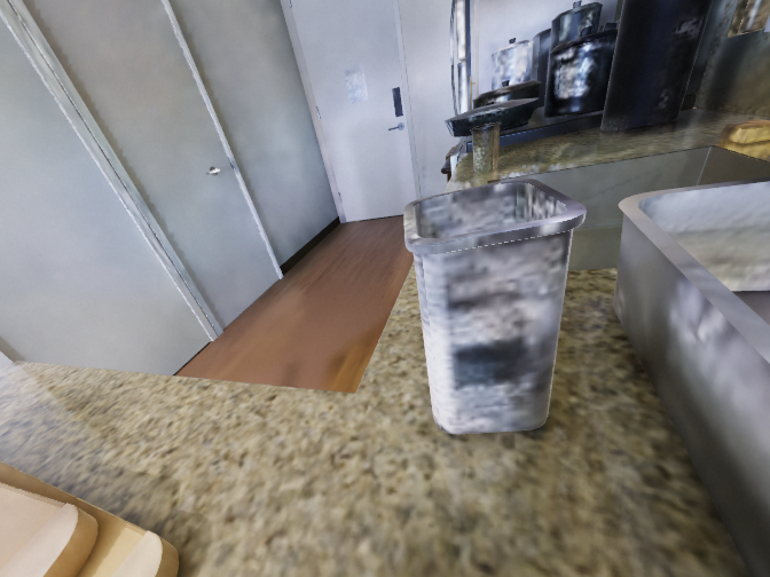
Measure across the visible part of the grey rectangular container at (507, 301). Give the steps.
Physical span ≈ 14.9 cm
Endpoints: (488, 184), (528, 430)
Span in pixels = √((528 − 488)² + (430 − 184)²) = 249 px
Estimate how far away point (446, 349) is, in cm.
16.0
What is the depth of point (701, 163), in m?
0.581
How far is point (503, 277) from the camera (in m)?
0.134
